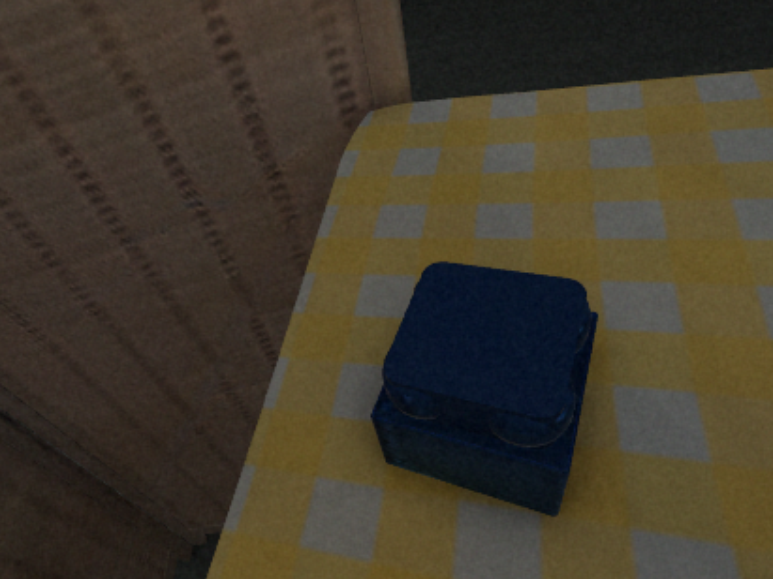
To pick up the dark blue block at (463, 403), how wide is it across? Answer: 6 cm.
